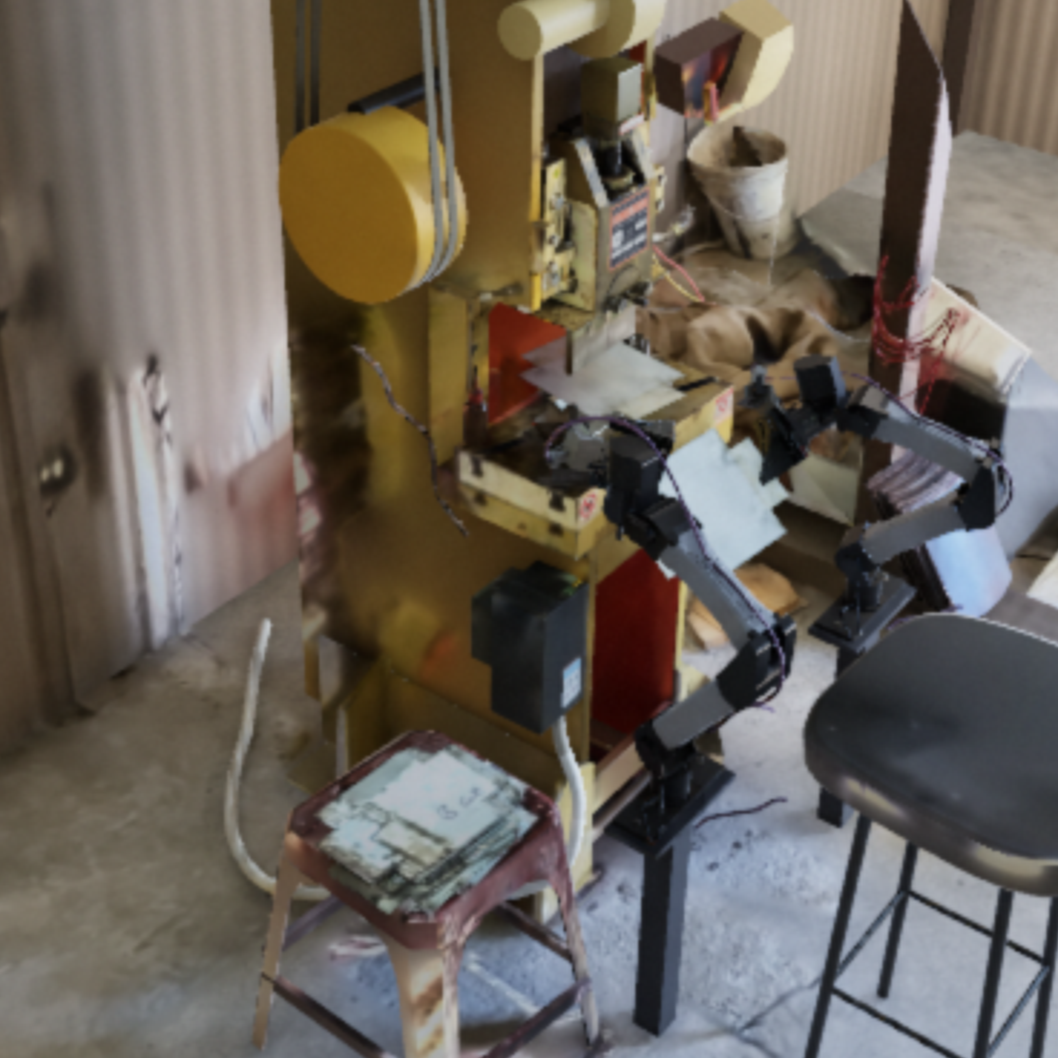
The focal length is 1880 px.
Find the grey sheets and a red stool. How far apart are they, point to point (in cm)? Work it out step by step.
Grey sheets: at (386, 806), depth ~ 284.0 cm
Red stool: at (418, 970), depth ~ 274.7 cm
Gap in the image plane ~ 22.4 cm
Depth gap = 284.0 - 274.7 = 9.3 cm
Distance = sqrt(gap in the image plane**2 + depth gap**2) = sqrt(22.4**2 + 9.3**2) = 24.3 cm
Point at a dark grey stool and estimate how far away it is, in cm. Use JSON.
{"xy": [947, 771], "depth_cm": 265.5}
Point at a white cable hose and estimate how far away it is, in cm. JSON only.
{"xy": [254, 688], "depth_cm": 384.8}
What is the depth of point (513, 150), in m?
2.825
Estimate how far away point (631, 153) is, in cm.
296.2
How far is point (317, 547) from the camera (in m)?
3.512
